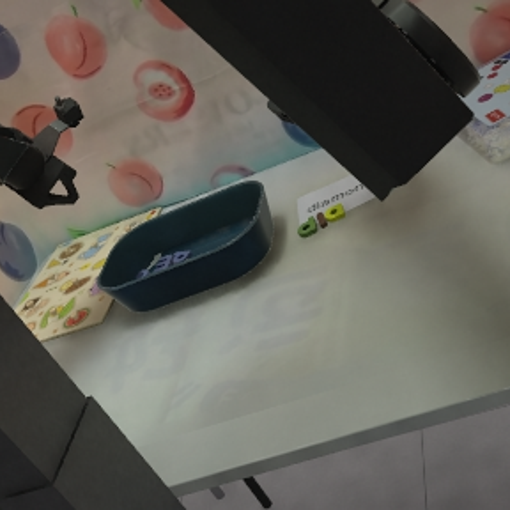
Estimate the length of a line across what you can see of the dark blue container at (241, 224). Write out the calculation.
True size ≈ 24.9 cm
Edge pixels: (98, 288), (272, 217)
Apparent size = √((272 - 98)² + (288 - 217)²) = 188 px
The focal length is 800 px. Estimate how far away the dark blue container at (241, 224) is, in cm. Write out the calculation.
Depth = focal length · true size / apparent size = 800 · 24.9 / 188 = 106.0 cm
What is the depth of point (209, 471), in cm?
74.1
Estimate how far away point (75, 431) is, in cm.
50.8
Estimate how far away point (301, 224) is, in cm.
104.0
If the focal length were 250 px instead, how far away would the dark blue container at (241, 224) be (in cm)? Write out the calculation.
Depth = focal length · true size / apparent size = 250 · 24.9 / 188 = 33.1 cm
